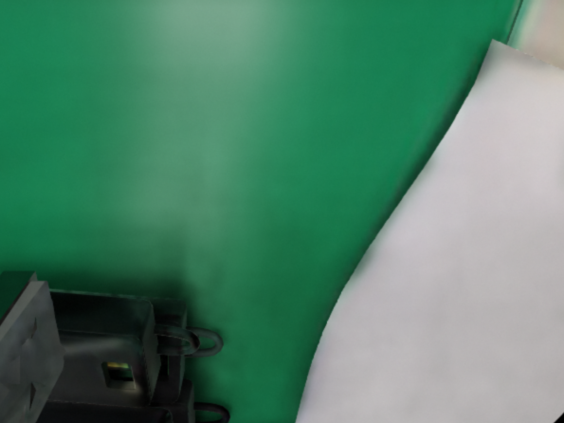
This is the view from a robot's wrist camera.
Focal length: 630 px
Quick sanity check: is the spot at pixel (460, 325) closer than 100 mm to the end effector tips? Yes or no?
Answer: No
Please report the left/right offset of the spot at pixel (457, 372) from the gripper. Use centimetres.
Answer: 5.6 cm to the right to line up with the spot at pixel (457, 372).
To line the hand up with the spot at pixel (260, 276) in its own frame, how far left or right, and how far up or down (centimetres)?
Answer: Aligning the claw with the spot at pixel (260, 276) in the gripper's frame takes 1.7 cm to the left and 6.3 cm down.
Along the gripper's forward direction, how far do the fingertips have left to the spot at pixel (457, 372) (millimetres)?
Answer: The spot at pixel (457, 372) is 115 mm ahead.
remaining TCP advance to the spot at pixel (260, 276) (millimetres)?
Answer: Around 119 mm to go.
